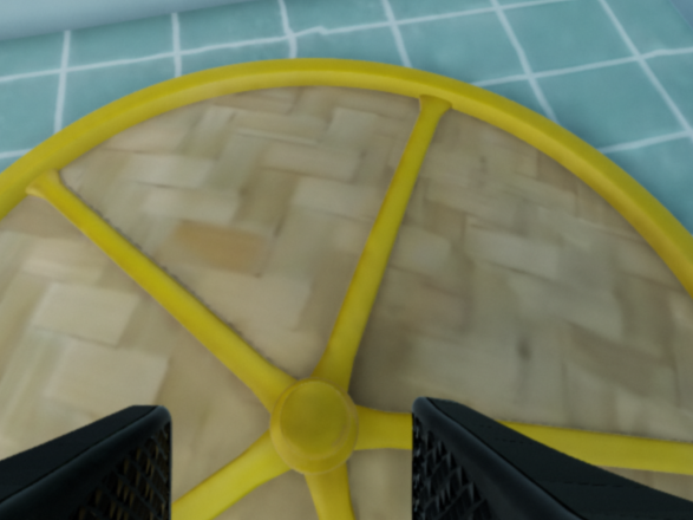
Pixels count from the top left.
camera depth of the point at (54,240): 5.7 inches
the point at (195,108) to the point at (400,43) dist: 3.7 inches
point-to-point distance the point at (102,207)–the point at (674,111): 8.3 inches
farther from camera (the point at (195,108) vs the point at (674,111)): the point at (674,111)
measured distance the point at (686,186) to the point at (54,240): 8.3 inches
